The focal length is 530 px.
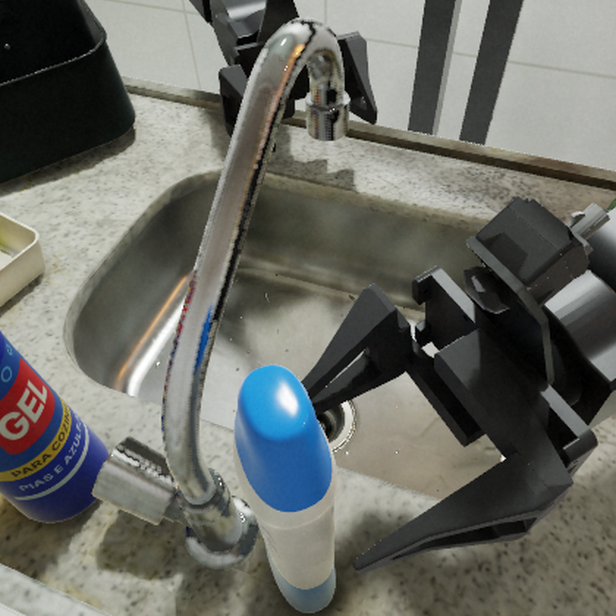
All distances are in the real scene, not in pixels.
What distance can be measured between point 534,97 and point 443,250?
108.4 cm

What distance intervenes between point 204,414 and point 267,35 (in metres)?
0.374

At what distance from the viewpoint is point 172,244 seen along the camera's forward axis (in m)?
0.624

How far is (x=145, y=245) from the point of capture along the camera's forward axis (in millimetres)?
572

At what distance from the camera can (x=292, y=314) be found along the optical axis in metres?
0.645

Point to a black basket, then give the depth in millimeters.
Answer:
(37, 66), 709 millimeters

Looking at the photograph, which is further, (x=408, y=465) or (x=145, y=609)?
(x=408, y=465)

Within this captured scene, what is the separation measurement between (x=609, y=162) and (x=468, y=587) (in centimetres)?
149.0

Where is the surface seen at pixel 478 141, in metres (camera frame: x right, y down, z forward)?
(0.302, -0.294, 0.945)

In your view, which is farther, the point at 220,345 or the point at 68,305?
the point at 220,345

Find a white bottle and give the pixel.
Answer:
(289, 550)

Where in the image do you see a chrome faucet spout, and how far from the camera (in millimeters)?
(251, 151), 209 millimeters

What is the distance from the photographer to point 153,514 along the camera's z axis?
31.4cm

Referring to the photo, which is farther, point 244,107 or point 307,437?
point 244,107

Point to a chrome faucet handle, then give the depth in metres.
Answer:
(135, 468), 0.308 metres

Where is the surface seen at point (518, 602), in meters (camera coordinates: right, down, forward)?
(0.128, 0.179, 0.320)

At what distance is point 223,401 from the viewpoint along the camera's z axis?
57.5cm

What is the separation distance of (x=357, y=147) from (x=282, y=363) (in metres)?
0.261

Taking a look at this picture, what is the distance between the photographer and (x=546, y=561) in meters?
0.334

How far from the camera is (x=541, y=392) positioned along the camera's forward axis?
205 millimetres

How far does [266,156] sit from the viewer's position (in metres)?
0.214
